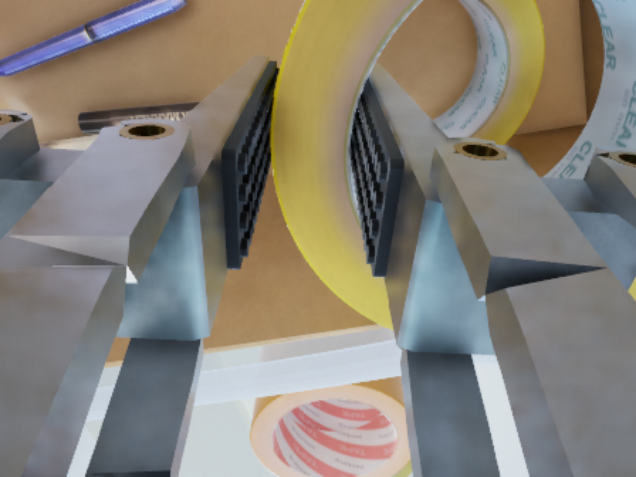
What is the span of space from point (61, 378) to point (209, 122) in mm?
56

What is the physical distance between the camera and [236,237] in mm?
70

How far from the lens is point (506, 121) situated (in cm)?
25.8

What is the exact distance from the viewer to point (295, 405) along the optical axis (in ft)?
0.842

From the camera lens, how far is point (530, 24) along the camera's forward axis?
0.767 feet

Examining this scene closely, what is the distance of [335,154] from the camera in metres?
0.105

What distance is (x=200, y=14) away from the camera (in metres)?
0.286

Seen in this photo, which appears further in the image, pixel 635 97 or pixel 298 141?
pixel 635 97

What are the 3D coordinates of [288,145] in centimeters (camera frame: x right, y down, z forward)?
(-0.7, -2.1, 10.4)

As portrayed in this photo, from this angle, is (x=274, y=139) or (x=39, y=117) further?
(x=39, y=117)

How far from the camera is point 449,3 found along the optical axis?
0.284 meters

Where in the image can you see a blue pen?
(71, 44)

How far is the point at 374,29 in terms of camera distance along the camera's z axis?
92mm

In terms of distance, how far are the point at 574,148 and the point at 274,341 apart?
0.135 m

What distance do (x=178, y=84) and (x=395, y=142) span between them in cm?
27.2

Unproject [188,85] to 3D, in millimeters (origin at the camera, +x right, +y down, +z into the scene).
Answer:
(-86, -101, 307)

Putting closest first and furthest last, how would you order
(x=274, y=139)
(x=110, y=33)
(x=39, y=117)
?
(x=274, y=139)
(x=110, y=33)
(x=39, y=117)

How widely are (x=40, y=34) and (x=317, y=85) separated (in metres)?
0.279
